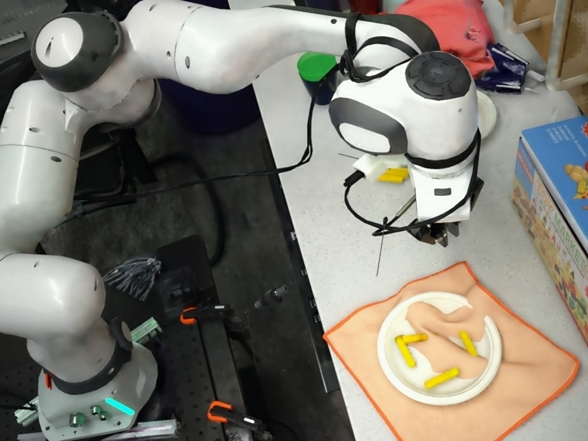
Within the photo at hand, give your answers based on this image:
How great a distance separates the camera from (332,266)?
1.072 metres

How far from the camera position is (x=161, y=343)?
1.192m

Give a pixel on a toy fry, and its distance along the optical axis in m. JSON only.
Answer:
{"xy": [449, 376], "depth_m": 0.905}

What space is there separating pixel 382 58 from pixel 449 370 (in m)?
0.457

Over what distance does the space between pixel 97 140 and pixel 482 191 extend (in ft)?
4.472

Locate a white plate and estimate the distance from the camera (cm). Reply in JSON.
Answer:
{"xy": [400, 377], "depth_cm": 92.0}

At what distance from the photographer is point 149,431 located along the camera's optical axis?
3.524ft

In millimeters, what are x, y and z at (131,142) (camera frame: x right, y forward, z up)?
(-489, 1892, 235)

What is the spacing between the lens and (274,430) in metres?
1.821

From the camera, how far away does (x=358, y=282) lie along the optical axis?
1044mm

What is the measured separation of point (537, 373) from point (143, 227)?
1750mm

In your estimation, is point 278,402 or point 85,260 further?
point 85,260

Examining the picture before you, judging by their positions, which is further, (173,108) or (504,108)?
(173,108)

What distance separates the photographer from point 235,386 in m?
1.130

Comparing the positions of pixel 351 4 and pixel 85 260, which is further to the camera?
pixel 85 260

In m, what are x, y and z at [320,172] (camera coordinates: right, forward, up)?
(0.050, 1.198, 0.092)

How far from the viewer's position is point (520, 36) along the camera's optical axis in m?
1.295

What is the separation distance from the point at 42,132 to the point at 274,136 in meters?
0.528

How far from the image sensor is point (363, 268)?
1.057m
